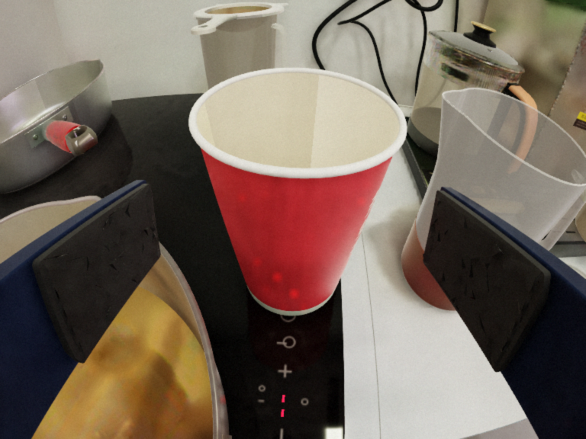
Question: In the wrist view, how should the gripper be shifted to sit in line with the red paper cup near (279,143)? (in cm) Roughly is fine. Return JSON. Positive means right and up.
Answer: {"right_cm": -1, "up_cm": 1}

Question: In the wrist view, how should the gripper be shifted to sit in line with the empty steel saucepan near (69,118)? (in cm) Roughly is fine. Return JSON. Count right and up as positive.
Answer: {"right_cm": -25, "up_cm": 4}

Question: In the wrist view, how should the gripper be shifted to sit in line with point (326,326)? (in cm) Roughly is fine. Return JSON. Count right and up as positive.
Answer: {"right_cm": 2, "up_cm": -10}

Question: In the wrist view, how should the gripper be shifted to sit in line with point (289,423)? (in cm) Roughly is fine. Return JSON. Use signs: + is right and up.
Answer: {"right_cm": 0, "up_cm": -13}

Question: In the wrist view, how should the gripper be shifted to sit in line with point (349,345)? (in cm) Roughly is fine. Return JSON. Count right and up as positive.
Answer: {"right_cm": 6, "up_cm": -18}

Question: What forward distance along the tool axis separates the fingertips from the red paper cup? (in cm) Roughly is fine. Return JSON.
Answer: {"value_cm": 10}

